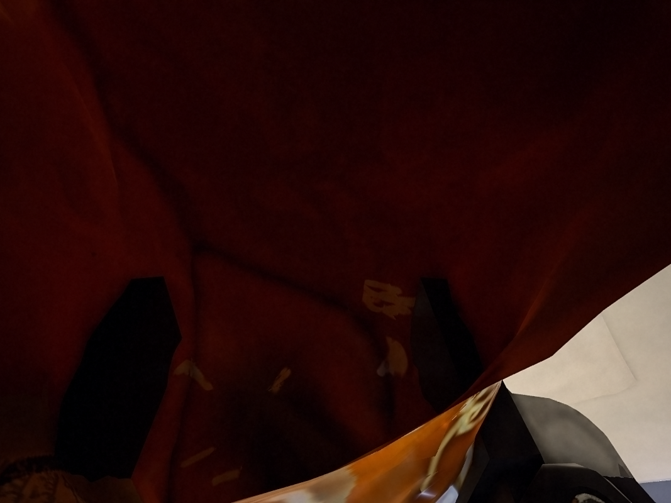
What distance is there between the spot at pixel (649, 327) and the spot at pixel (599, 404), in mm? The straight-line distance between the spot at pixel (649, 327) and the spot at pixel (599, 404) is 114 mm.
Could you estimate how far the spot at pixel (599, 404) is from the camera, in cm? From where the picture was taken, the spot at pixel (599, 404) is about 38 cm away.
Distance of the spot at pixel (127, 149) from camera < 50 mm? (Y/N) N
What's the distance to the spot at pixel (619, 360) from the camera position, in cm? The spot at pixel (619, 360) is at a depth of 34 cm.
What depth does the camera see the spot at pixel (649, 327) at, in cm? The distance between the lens and the spot at pixel (649, 327) is 32 cm.
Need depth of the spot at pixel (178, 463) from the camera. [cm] The range from the camera to the spot at pixel (178, 463) is 7 cm.
